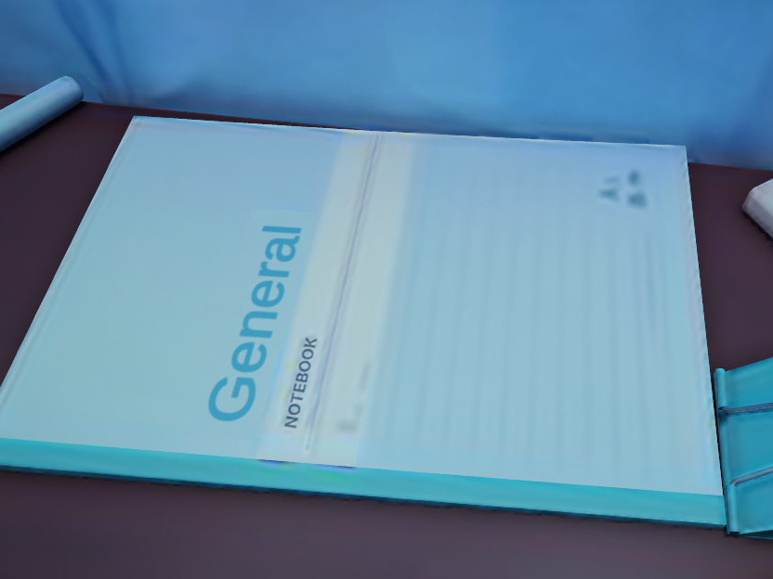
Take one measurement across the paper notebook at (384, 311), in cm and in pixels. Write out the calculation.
Real size ≈ 20.8 cm
Edges: (51, 284), (705, 337)
Size in the image = √((705 - 51)² + (337 - 284)²) = 656 px
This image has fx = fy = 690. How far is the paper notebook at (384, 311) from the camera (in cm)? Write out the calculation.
Depth = focal length × real size / size in the image = 690 × 20.8 / 656 = 21.9 cm
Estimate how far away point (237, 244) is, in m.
0.233
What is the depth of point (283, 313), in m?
0.219
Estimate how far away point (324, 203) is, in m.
0.243
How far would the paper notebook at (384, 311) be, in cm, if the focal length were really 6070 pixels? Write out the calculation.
Depth = focal length × real size / size in the image = 6070 × 20.8 / 656 = 192.5 cm
